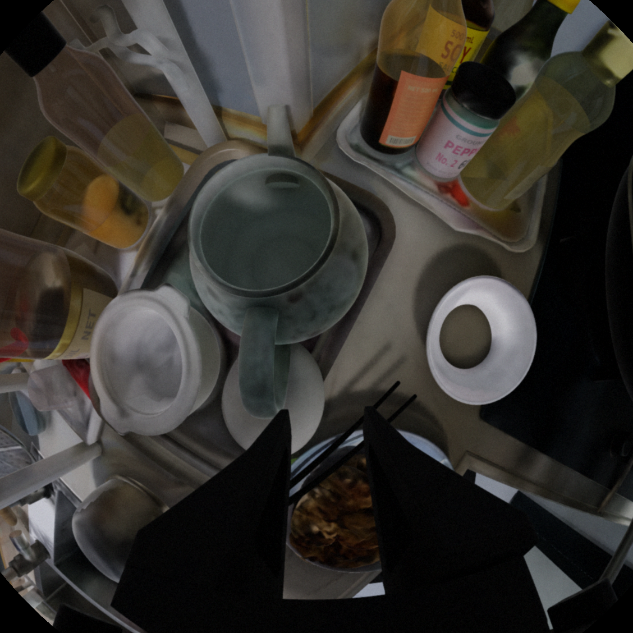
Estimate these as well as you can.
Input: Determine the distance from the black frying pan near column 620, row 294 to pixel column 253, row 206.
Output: approx. 33.4 centimetres
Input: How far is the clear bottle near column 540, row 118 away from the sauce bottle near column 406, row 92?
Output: approx. 11.4 centimetres
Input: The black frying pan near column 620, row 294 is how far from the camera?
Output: approx. 13.5 centimetres
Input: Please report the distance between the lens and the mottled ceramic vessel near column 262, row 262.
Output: approx. 25.7 centimetres
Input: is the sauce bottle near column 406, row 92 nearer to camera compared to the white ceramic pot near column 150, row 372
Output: yes
